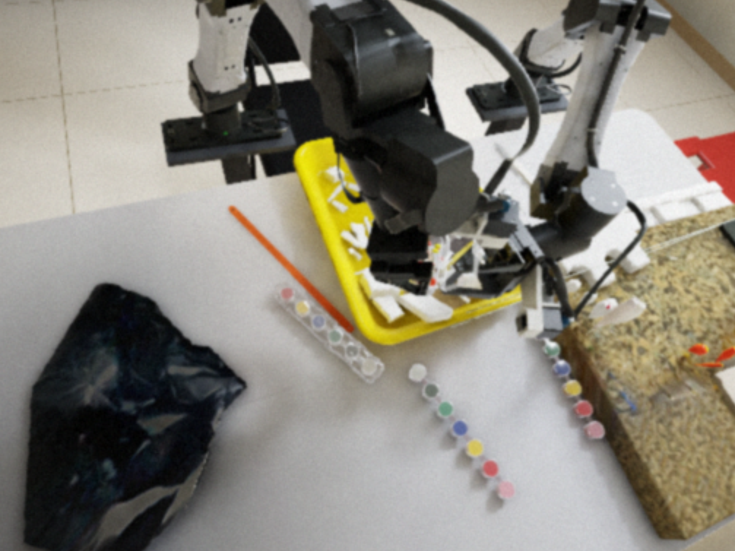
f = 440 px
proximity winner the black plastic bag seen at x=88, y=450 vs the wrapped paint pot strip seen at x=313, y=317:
black plastic bag
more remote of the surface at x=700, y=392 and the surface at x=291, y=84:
surface at x=291, y=84
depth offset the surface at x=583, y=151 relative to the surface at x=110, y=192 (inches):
-43.1
